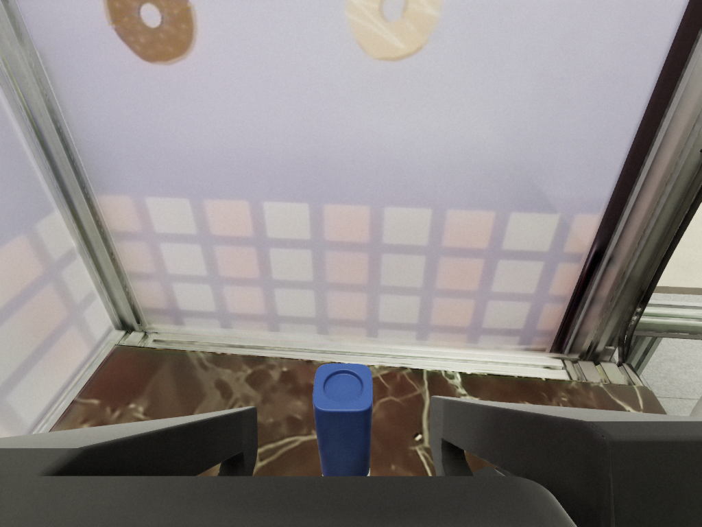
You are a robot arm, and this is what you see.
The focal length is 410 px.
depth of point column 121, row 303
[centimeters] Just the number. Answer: 58.7
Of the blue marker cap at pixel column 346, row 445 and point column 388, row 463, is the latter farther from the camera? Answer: Yes
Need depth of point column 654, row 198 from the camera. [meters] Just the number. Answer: 0.448
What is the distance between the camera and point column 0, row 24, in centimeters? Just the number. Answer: 38.6
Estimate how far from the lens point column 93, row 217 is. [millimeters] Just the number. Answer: 530
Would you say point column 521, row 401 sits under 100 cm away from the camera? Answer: Yes
